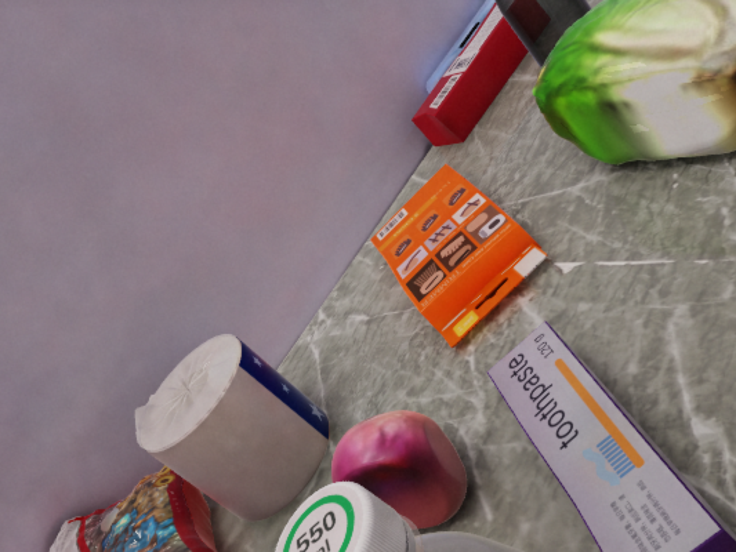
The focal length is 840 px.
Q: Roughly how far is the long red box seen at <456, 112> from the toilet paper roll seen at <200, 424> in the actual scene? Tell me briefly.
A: About 42.5 centimeters.
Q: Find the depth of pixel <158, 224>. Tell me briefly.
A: 74.5 centimeters or so.
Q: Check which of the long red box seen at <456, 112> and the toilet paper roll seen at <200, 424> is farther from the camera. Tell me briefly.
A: The more distant is the long red box.
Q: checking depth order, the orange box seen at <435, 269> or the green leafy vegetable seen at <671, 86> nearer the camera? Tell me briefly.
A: The green leafy vegetable is closer.
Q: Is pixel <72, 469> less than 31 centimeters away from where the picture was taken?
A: No.
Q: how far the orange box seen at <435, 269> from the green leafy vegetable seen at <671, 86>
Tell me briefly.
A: I'd say 22.9 centimeters.
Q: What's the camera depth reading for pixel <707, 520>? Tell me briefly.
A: Pixel <707, 520> sits about 34.9 centimeters away.
